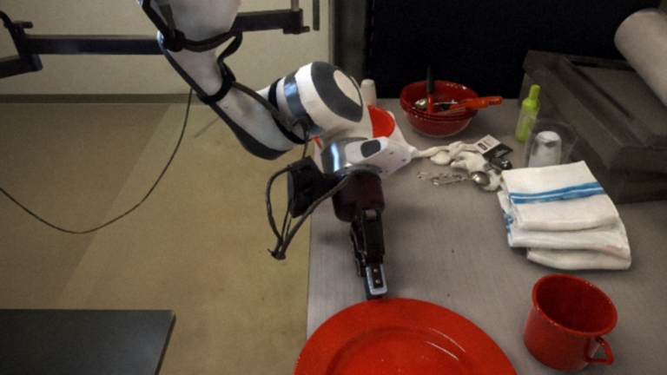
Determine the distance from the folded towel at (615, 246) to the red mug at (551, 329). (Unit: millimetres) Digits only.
224
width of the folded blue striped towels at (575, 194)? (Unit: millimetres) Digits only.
147
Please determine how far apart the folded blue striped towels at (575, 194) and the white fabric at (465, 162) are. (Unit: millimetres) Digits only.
207
